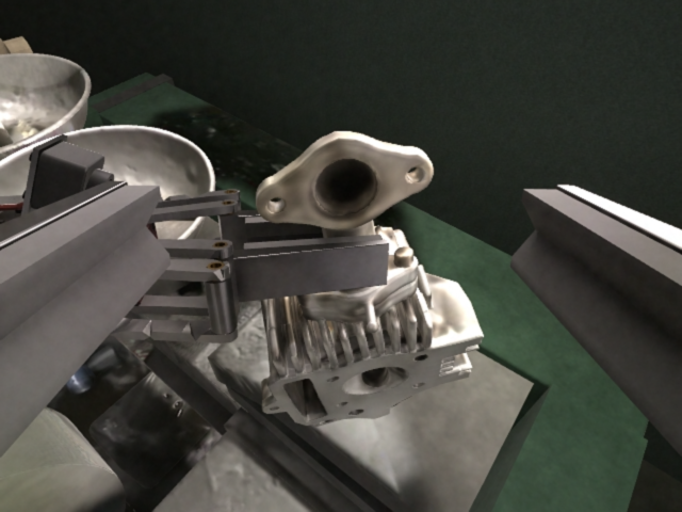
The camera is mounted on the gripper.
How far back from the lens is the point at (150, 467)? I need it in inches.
about 47.2 in
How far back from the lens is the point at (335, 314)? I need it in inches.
about 8.7 in
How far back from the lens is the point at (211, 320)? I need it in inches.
about 6.5 in
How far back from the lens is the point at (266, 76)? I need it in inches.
about 54.5 in
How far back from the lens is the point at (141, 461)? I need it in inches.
about 45.1 in
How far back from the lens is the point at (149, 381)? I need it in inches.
about 49.7 in
